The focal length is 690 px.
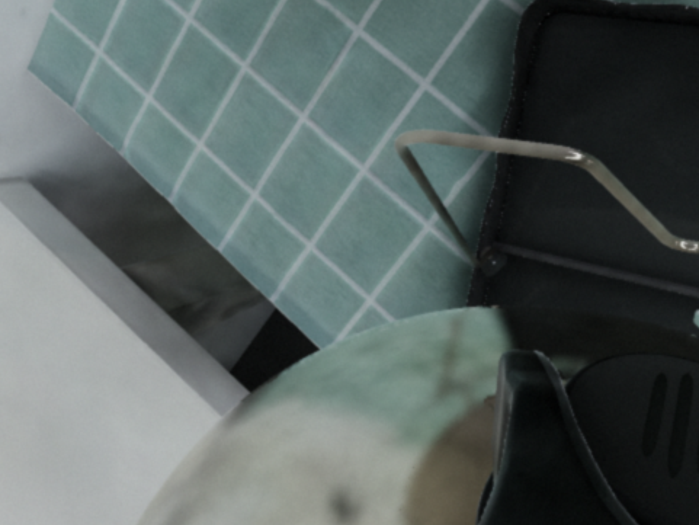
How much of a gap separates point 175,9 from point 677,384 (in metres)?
0.311

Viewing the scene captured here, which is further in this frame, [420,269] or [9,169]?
[9,169]

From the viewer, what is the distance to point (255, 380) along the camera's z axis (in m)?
1.316

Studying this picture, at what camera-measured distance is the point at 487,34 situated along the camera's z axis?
0.281 metres

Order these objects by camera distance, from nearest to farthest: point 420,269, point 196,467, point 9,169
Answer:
point 196,467 → point 420,269 → point 9,169

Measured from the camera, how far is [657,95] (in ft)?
0.838

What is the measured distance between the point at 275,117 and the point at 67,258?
177mm

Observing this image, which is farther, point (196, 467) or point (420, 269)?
point (420, 269)

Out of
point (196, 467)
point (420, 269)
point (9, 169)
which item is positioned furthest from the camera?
point (9, 169)

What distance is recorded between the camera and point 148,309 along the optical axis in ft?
1.400

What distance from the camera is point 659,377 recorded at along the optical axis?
10.8 cm

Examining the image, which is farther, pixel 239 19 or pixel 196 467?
pixel 239 19

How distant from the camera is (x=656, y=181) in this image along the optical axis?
26.2 cm

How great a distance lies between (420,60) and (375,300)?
4.39 inches

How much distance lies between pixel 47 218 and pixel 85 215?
0.123 m

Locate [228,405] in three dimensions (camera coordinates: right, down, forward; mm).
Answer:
(-69, 82, 399)

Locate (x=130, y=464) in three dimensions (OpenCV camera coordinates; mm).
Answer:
(-135, 124, 427)

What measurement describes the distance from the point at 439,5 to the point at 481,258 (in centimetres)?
10.8

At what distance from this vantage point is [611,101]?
26.3 centimetres

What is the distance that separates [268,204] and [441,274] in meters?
0.094

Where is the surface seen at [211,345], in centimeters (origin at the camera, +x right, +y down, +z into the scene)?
(-22.2, 13.3, 111.2)

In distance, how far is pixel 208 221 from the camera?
361 mm

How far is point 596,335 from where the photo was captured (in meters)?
0.175
